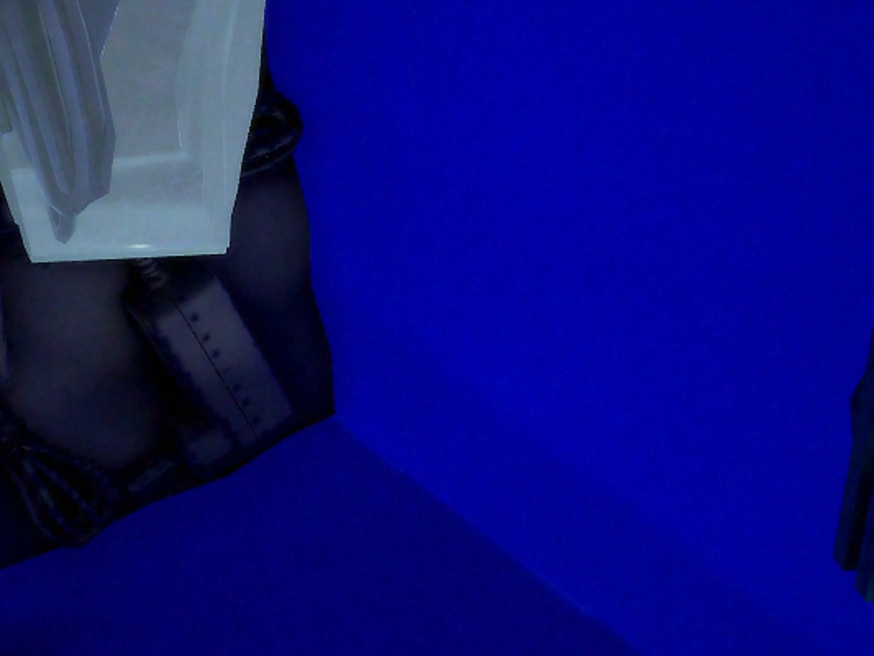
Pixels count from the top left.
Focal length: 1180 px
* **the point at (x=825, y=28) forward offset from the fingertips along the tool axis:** 11.3 cm
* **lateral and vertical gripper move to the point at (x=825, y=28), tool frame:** 7.5 cm right, 1.5 cm up
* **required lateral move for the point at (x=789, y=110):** right
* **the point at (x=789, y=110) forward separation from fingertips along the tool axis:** 12.0 cm
